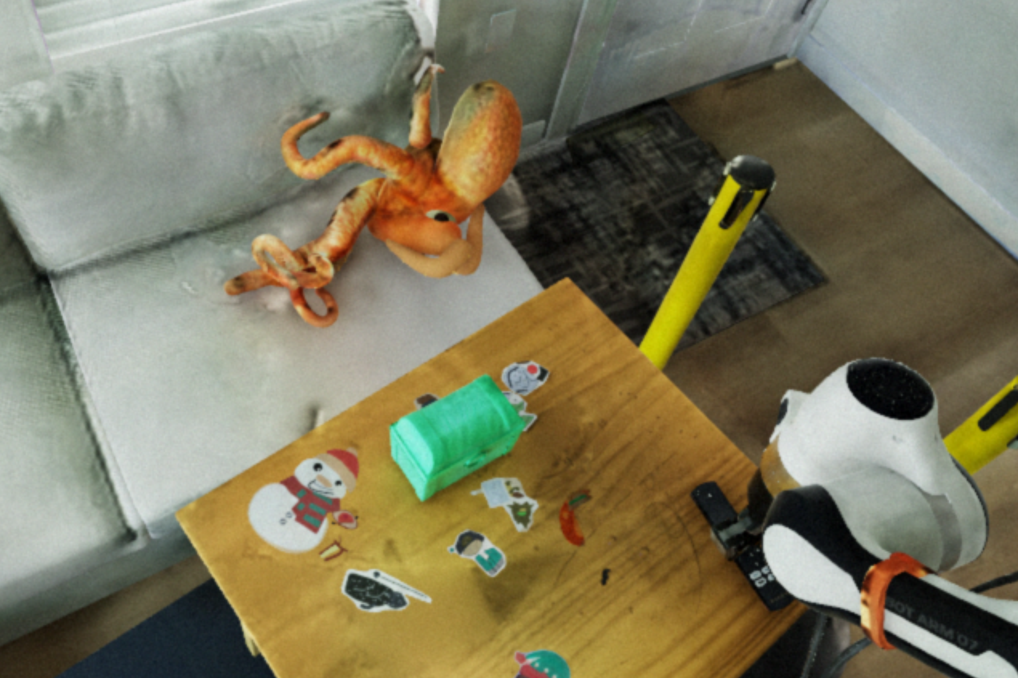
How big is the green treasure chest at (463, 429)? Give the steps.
Actual size ≈ 14.8 cm
Edge pixels: (400, 466), (509, 404)
Size in the image = √((509 - 400)² + (466 - 404)²) = 125 px
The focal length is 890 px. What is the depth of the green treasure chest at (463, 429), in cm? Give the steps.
Distance = focal length × actual size / size in the image = 890 × 14.8 / 125 = 105.4 cm
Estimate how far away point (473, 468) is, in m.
1.042
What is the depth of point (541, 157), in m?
2.674
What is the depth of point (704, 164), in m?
2.732
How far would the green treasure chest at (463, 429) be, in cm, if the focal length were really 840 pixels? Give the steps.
Distance = focal length × actual size / size in the image = 840 × 14.8 / 125 = 99.5 cm
